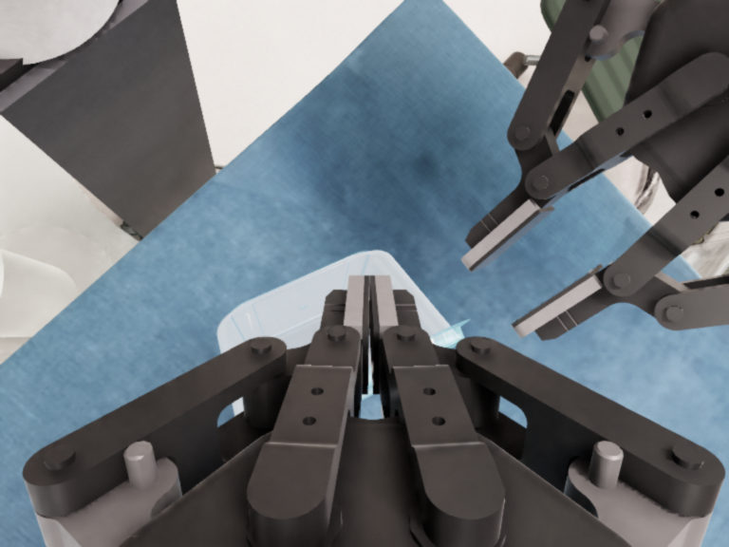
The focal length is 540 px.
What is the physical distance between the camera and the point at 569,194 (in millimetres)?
403

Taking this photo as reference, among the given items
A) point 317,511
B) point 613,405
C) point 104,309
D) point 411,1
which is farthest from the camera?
point 411,1

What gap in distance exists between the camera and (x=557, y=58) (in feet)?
0.601

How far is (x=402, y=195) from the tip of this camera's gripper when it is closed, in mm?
214

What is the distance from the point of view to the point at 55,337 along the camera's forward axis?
32.2 cm

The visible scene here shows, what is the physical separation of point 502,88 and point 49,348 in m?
0.353

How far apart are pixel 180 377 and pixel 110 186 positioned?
1.598ft

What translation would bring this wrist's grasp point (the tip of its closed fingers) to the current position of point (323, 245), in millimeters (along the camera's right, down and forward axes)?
(-29, -31, 186)

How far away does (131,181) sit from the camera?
22.57 inches

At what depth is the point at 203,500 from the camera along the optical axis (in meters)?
0.089

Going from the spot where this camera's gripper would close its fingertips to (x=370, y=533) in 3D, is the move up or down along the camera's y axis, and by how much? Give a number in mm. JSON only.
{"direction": "down", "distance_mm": 28}

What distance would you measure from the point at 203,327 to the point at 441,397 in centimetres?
26.3

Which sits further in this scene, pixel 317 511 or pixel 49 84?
pixel 49 84

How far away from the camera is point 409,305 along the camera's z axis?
0.163 metres

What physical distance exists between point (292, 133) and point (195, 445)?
28.5cm

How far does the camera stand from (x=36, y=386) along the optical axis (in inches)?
12.47

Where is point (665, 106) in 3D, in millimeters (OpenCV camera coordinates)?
(92, -51, 164)

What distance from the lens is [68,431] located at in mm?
318

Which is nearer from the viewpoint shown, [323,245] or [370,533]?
[370,533]

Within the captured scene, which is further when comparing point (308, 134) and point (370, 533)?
point (308, 134)

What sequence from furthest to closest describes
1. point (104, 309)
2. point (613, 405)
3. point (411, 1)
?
point (411, 1)
point (104, 309)
point (613, 405)

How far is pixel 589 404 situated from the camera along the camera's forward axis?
11.0cm

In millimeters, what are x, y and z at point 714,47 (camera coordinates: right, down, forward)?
(105, -67, 160)

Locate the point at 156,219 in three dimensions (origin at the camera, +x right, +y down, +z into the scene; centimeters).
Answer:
(-29.0, -7.5, 74.5)

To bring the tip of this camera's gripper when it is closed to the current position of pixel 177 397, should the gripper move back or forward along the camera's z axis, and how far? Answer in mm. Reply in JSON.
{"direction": "back", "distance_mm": 62}

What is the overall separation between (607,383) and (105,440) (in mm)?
373

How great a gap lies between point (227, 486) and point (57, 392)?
28.0 cm
